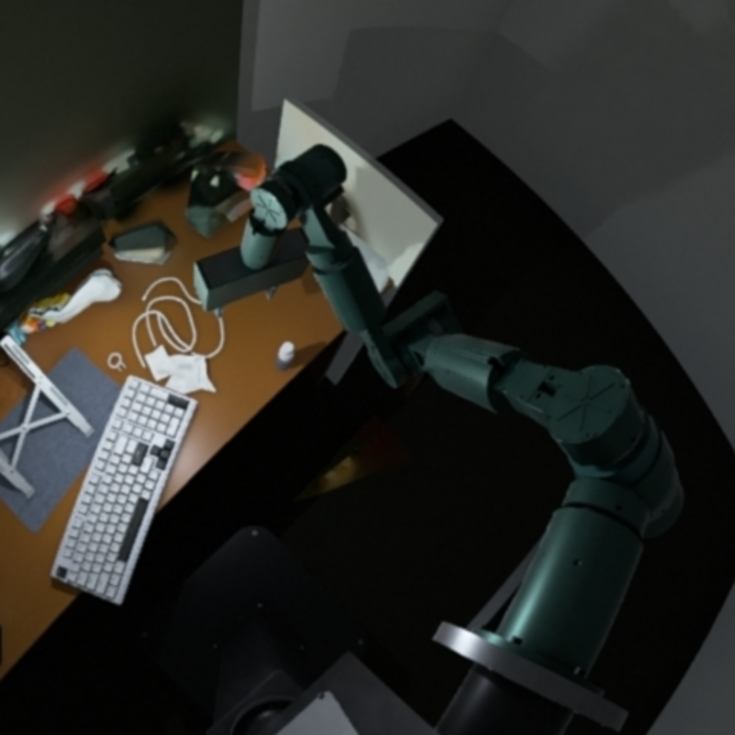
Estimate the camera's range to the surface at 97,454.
80.2 centimeters.
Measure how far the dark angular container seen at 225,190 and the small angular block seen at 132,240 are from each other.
22.8 centimeters.
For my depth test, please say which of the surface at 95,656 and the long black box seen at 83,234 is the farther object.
The surface at 95,656.
